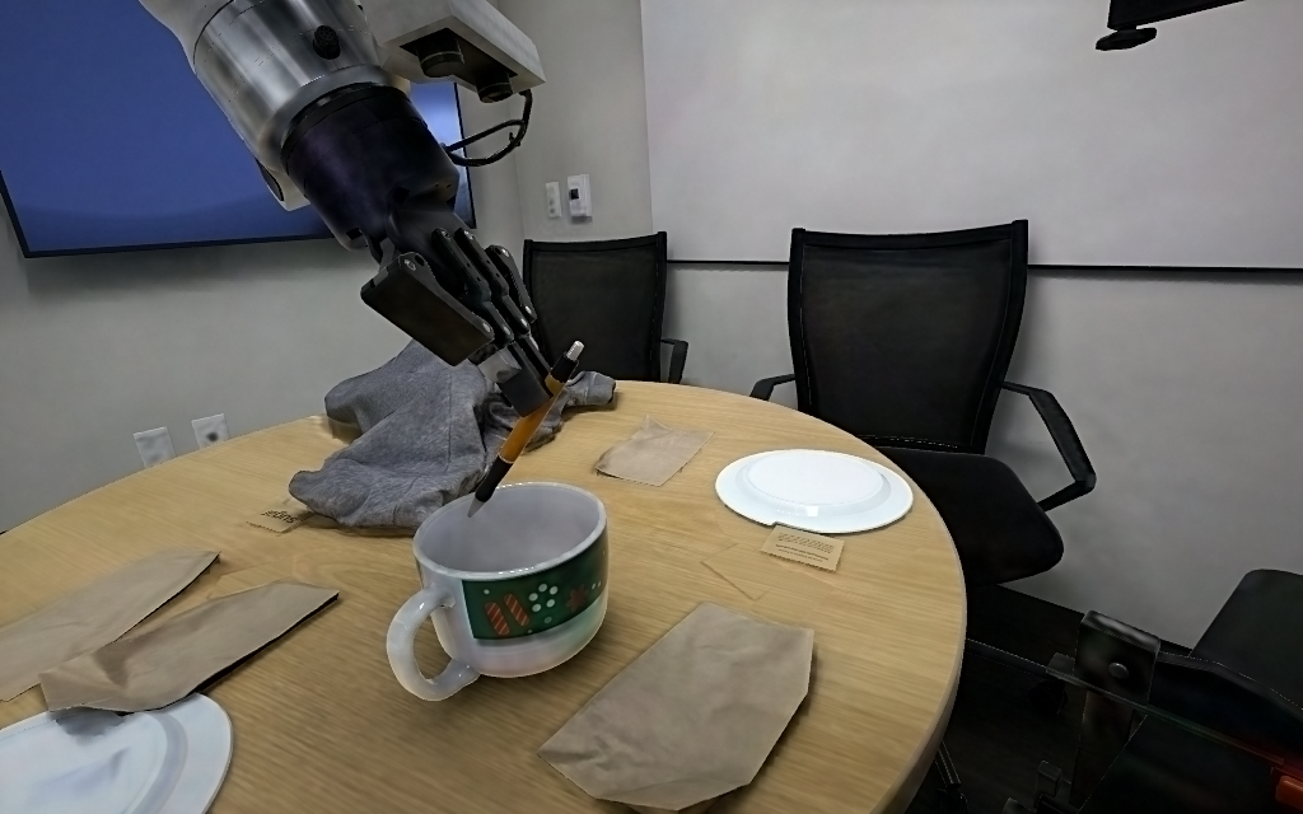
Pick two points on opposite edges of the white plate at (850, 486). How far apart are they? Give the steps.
Real span ~ 18.6 cm
Edges: (717, 476), (910, 504)
Span in the image = sqrt((910 - 717)**2 + (504 - 476)**2) = 195 px
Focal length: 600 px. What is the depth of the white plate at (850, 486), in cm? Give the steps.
Depth = focal length * real span / span in the image = 600 * 18.6 / 195 = 57.2 cm
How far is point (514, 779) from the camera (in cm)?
30.7
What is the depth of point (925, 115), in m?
1.27
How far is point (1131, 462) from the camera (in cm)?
120.2
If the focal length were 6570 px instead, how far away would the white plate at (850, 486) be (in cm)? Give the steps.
Depth = focal length * real span / span in the image = 6570 * 18.6 / 195 = 626.7 cm
